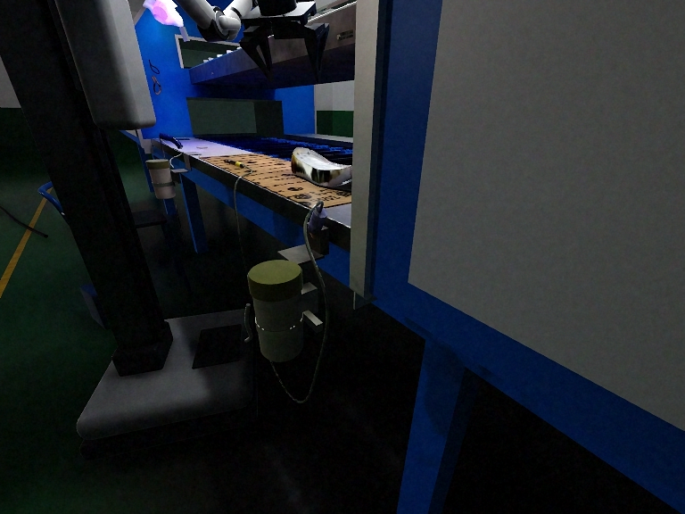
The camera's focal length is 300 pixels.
### Which lies at a shorter distance from the camera: the cylindrical container seen at (289, 300) or the thin flexible tube seen at (314, 264)?
thin flexible tube

### Give me the depth of point (588, 69). [cm]
14.9

### What distance separates the shoe sole seen at (314, 161) from the cylindrical container seen at (289, 300) in cm?
45.8

### How far does the shoe sole seen at (314, 161) lie from the point of view of this shot in cm?
75.5

